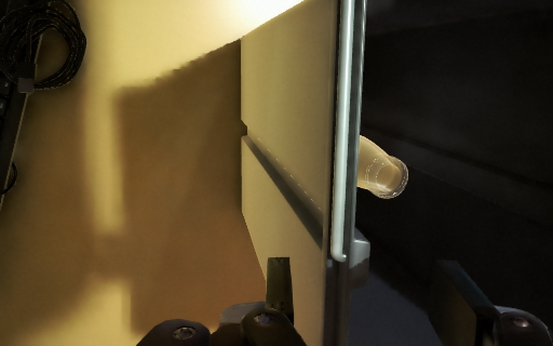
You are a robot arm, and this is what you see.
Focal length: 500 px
* **the surface at (187, 252)/the surface at (410, 121) farther from lens:** the surface at (187, 252)
* **the surface at (115, 256)/the surface at (296, 222) farther from lens:** the surface at (115, 256)
* **camera depth of the surface at (151, 311):** 55.1 cm
* **the surface at (115, 256) / the surface at (91, 270) distance:** 2.8 cm
* **measured depth of the surface at (157, 8):** 48.2 cm
* **camera-to-surface at (91, 270) distance:** 52.6 cm
* **the surface at (187, 252) distance from the surface at (151, 311):** 7.8 cm
* **the surface at (410, 121) to the surface at (157, 8) straight line:** 26.4 cm
